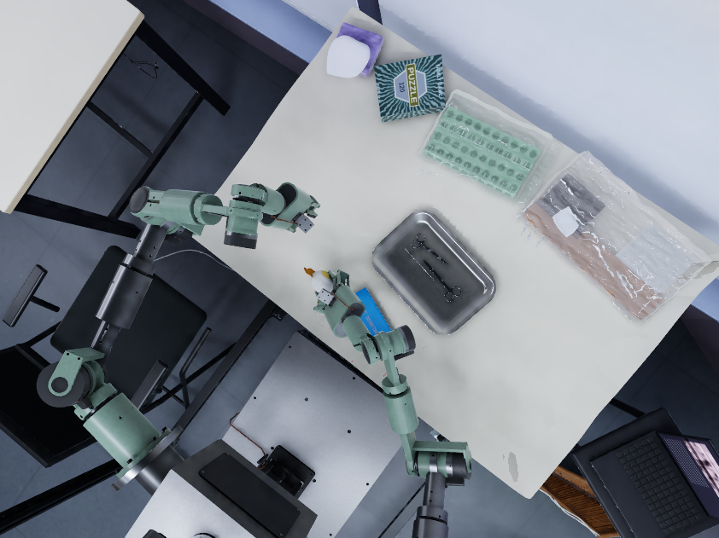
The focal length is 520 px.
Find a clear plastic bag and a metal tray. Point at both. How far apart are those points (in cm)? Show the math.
Clear plastic bag: pixel (627, 245), depth ~ 125.6 cm
Metal tray: pixel (463, 266), depth ~ 137.6 cm
Offset across the image ~ 36.7 cm
Depth offset = 137.6 - 125.6 = 12.0 cm
Straight-line distance = sqrt(offset across the image**2 + depth offset**2) = sqrt(36.7**2 + 12.0**2) = 38.6 cm
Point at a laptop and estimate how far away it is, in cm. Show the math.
Position in the image: (657, 500)
Edges: (621, 444), (675, 532)
Size in the image = sqrt((675 - 621)**2 + (532 - 444)**2) = 103 px
True size ~ 28.3 cm
Depth = focal length * true size / size in the image = 520 * 28.3 / 103 = 142.9 cm
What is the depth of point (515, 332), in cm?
135.4
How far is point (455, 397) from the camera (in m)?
1.383
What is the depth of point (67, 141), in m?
2.440
